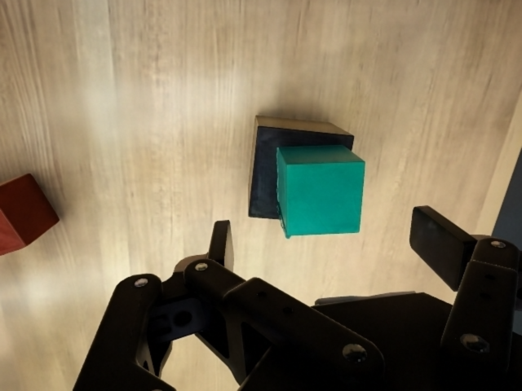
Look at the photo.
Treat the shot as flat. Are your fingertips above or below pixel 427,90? below
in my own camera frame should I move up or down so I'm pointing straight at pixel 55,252 down
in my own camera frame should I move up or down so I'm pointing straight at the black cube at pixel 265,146 up
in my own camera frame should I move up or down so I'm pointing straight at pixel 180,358 down
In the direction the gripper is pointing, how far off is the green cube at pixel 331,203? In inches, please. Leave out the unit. 0.8
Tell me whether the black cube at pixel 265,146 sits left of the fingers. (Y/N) Y
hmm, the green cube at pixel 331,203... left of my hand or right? right
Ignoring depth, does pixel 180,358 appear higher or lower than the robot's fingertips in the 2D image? lower
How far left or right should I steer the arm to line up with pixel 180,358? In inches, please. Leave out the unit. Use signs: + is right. -4.4
